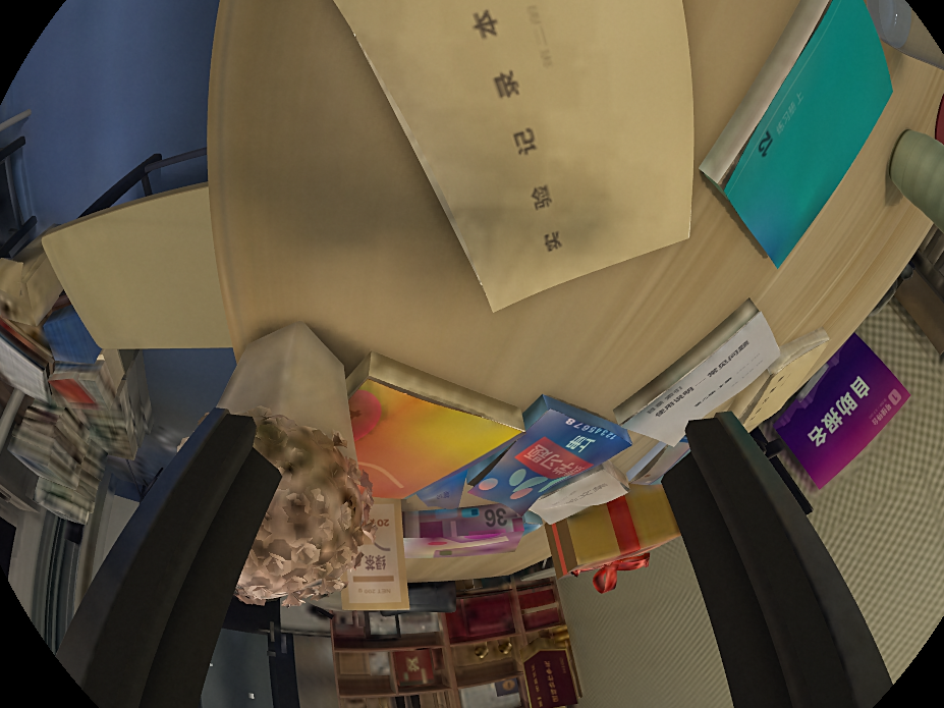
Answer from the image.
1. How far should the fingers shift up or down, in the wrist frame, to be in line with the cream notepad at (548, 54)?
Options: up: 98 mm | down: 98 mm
up: 98 mm
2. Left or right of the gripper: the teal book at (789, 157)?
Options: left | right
right
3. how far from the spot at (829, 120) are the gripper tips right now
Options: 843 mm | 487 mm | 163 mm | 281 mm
281 mm
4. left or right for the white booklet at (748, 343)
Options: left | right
right
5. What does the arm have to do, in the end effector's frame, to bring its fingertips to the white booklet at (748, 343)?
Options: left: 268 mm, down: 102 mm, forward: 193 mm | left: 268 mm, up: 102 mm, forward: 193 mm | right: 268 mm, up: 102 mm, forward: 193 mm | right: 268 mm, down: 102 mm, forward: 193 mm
right: 268 mm, down: 102 mm, forward: 193 mm
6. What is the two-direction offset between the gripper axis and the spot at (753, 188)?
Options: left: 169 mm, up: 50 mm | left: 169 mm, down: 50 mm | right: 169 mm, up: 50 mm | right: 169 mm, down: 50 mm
right: 169 mm, up: 50 mm
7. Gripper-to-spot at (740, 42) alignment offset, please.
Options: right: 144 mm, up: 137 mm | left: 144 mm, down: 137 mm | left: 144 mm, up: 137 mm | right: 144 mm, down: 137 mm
right: 144 mm, up: 137 mm
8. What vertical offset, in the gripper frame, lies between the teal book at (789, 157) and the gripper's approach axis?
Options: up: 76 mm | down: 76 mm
up: 76 mm
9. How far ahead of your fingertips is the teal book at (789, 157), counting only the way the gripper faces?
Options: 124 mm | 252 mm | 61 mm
124 mm
